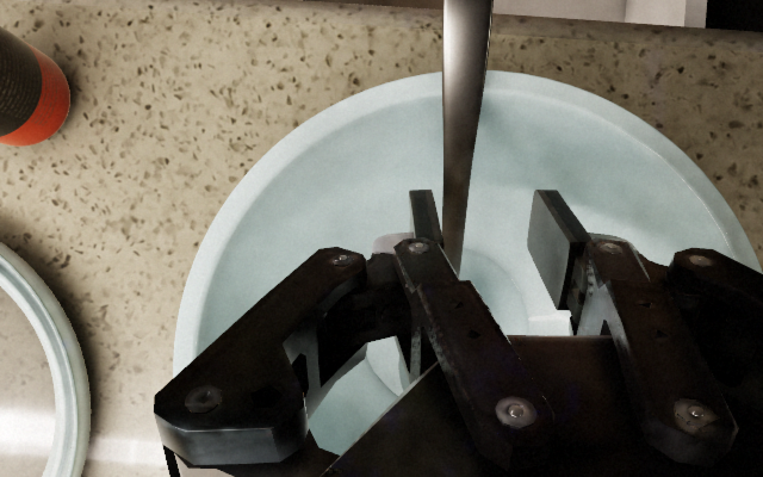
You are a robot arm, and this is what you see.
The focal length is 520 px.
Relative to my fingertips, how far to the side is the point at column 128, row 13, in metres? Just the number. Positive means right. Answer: -0.15
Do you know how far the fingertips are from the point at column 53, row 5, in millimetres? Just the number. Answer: 222
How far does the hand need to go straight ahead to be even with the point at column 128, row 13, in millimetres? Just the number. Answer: 108
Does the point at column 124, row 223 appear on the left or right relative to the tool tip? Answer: left
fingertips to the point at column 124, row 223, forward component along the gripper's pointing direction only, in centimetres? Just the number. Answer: 6
